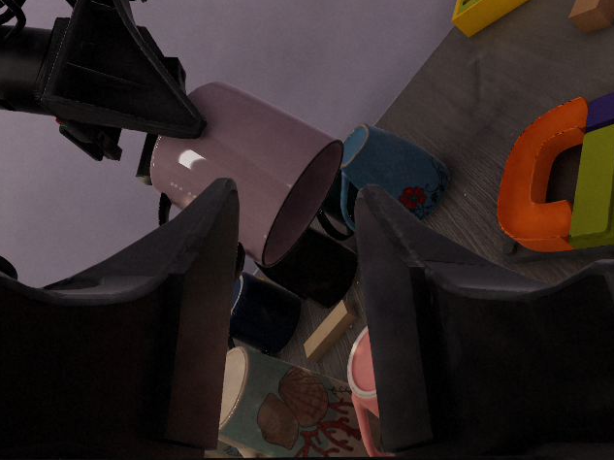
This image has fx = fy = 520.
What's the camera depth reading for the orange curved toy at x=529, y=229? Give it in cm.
40.5 centimetres
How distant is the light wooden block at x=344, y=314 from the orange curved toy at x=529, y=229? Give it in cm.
22.8 centimetres
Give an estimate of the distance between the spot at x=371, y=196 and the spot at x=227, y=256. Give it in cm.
4.0 centimetres
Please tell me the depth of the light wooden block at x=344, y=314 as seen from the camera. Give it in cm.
56.5 centimetres
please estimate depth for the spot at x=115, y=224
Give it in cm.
88.3 centimetres
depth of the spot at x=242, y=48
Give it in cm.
77.1 centimetres
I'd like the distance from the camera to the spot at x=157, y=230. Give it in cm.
10.2 centimetres
